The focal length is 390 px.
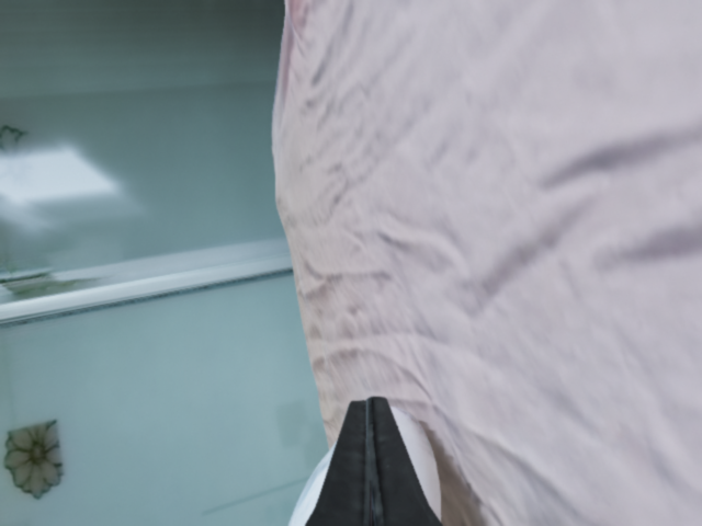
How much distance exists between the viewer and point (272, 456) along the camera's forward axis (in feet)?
2.675

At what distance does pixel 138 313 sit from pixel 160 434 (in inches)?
9.69

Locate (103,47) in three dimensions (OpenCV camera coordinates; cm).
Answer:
(-58.4, -50.9, 91.4)

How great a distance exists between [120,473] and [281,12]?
3.763ft

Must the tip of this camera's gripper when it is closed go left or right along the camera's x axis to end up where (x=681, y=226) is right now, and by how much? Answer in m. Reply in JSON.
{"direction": "right", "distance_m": 0.062}

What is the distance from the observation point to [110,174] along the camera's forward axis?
0.873 meters

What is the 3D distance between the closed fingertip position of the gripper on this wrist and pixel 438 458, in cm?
14.6

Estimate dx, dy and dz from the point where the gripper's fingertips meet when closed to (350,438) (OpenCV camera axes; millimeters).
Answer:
(-4, -2, -19)

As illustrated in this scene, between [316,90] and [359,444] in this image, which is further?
[316,90]

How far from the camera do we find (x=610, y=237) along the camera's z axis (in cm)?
9.2

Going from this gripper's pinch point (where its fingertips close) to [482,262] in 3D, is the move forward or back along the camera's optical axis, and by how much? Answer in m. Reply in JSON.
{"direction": "forward", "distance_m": 0.043}

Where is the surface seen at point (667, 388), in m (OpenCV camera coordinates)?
(0.072, 0.028, 0.088)

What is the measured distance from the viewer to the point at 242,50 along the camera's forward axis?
3.262 feet

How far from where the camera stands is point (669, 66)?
0.073m

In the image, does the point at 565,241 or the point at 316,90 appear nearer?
the point at 565,241

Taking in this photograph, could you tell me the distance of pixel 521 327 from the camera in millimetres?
130

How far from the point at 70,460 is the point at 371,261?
822 mm

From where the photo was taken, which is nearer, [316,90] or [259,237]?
[316,90]

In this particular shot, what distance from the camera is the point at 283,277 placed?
0.880 m

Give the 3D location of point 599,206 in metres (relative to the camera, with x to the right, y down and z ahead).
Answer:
(0.060, -0.014, 0.093)

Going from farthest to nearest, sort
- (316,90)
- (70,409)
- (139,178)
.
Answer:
(139,178), (70,409), (316,90)

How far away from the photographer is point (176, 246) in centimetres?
88.1

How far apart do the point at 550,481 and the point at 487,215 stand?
0.093 meters

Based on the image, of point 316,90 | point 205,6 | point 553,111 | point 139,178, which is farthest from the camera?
point 205,6

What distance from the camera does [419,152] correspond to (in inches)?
6.61

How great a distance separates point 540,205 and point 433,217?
60mm

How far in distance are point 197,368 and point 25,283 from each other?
39.6 cm
